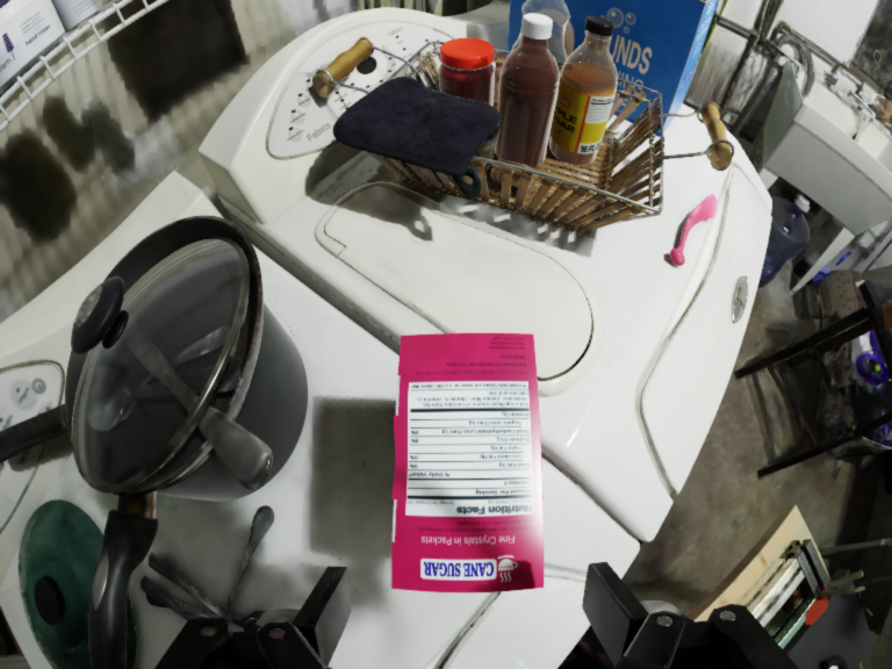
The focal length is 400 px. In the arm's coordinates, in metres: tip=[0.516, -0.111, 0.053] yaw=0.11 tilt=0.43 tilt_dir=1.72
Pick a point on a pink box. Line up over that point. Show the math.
Pink box: pixel (441, 437)
Going straight down, the gripper lands at: (465, 565)
Offset right in the image ≈ -0.010 m
Offset up in the image ≈ 0.057 m
Image right, in the arm's axes = (cos(yaw), sin(yaw)) = (cos(0.11), sin(0.11)) = (0.994, 0.110)
Image up, in the arm's axes = (-sin(yaw), cos(yaw)) = (-0.110, 0.994)
Move = offset right × image right + offset up × image up = -0.010 × (0.994, 0.110) + 0.057 × (-0.110, 0.994) = (-0.016, 0.056) m
New position = tip + move = (0.516, -0.111) + (-0.016, 0.056) = (0.500, -0.055) m
Distance to move = √((-0.016)² + 0.056²) = 0.058 m
Already lined up (within 0.02 m)? 0.058 ≥ 0.02, so no
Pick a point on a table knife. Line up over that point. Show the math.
Table knife: pixel (231, 436)
Going straight down, the gripper lands at: (465, 565)
Offset right in the image ≈ -0.105 m
Offset up in the image ≈ 0.052 m
Image right, in the arm's axes = (cos(yaw), sin(yaw)) = (cos(0.11), sin(0.11)) = (0.994, 0.110)
Image up, in the arm's axes = (-sin(yaw), cos(yaw)) = (-0.110, 0.994)
Move = offset right × image right + offset up × image up = -0.105 × (0.994, 0.110) + 0.052 × (-0.110, 0.994) = (-0.110, 0.040) m
New position = tip + move = (0.516, -0.111) + (-0.110, 0.040) = (0.406, -0.071) m
Distance to move = √((-0.110)² + 0.040²) = 0.117 m
Already lined up (within 0.02 m)? 0.117 ≥ 0.02, so no
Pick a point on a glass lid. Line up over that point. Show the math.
Glass lid: pixel (148, 357)
Going straight down, the gripper lands at: (465, 565)
Offset right in the image ≈ -0.164 m
Offset up in the image ≈ 0.087 m
Image right, in the arm's axes = (cos(yaw), sin(yaw)) = (cos(0.11), sin(0.11)) = (0.994, 0.110)
Image up, in the arm's axes = (-sin(yaw), cos(yaw)) = (-0.110, 0.994)
Move = offset right × image right + offset up × image up = -0.164 × (0.994, 0.110) + 0.087 × (-0.110, 0.994) = (-0.173, 0.068) m
New position = tip + move = (0.516, -0.111) + (-0.173, 0.068) = (0.343, -0.043) m
Distance to move = √((-0.173)² + 0.068²) = 0.186 m
Already lined up (within 0.02 m)? 0.186 ≥ 0.02, so no
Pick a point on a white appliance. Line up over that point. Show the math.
White appliance: pixel (688, 412)
Going straight down, the gripper lands at: (465, 565)
Offset right in the image ≈ 0.251 m
Offset up in the image ≈ 0.107 m
Image right, in the arm's axes = (cos(yaw), sin(yaw)) = (cos(0.11), sin(0.11)) = (0.994, 0.110)
Image up, in the arm's axes = (-sin(yaw), cos(yaw)) = (-0.110, 0.994)
Move = offset right × image right + offset up × image up = 0.251 × (0.994, 0.110) + 0.107 × (-0.110, 0.994) = (0.238, 0.134) m
New position = tip + move = (0.516, -0.111) + (0.238, 0.134) = (0.754, 0.023) m
Distance to move = √(0.238² + 0.134²) = 0.273 m
Already lined up (within 0.02 m)? 0.273 ≥ 0.02, so no
